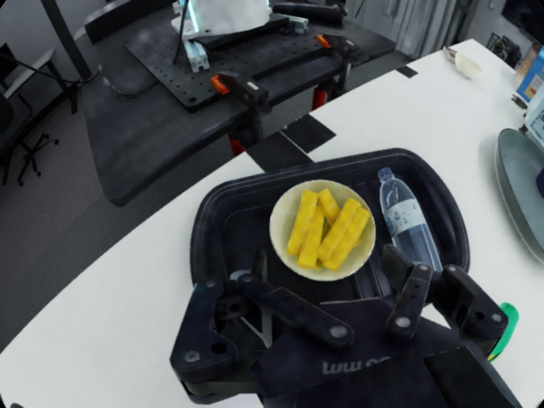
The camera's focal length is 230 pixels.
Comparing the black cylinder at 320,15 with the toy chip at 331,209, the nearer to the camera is the toy chip.
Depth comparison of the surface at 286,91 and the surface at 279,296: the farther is the surface at 286,91.
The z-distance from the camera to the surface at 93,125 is 11 inches.
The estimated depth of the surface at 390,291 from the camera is 7 inches.
